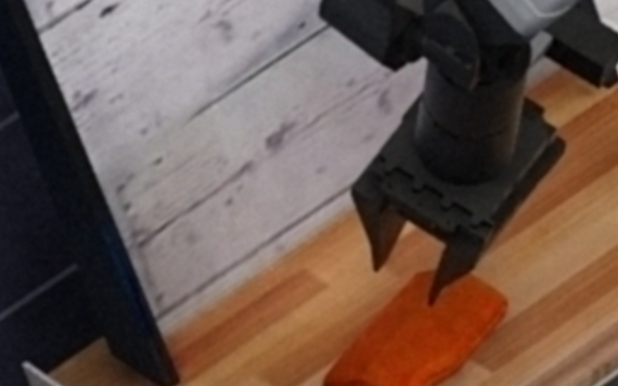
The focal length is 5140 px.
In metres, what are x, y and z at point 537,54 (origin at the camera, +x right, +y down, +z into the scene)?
(0.131, -0.079, 2.952)

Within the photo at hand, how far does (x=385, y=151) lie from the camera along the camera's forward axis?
2950 millimetres

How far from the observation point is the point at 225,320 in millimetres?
3151

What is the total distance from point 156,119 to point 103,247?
8.9 centimetres

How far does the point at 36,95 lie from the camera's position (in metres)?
3.007

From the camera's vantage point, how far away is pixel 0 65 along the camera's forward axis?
3.028 meters

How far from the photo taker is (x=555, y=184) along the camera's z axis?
3169 mm

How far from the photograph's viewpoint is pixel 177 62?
3087 mm

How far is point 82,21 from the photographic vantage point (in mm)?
3035

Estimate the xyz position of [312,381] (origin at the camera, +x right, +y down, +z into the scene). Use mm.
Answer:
(2, 113, 3077)

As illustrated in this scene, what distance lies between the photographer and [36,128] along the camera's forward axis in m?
3.039

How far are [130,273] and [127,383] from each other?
0.091 meters
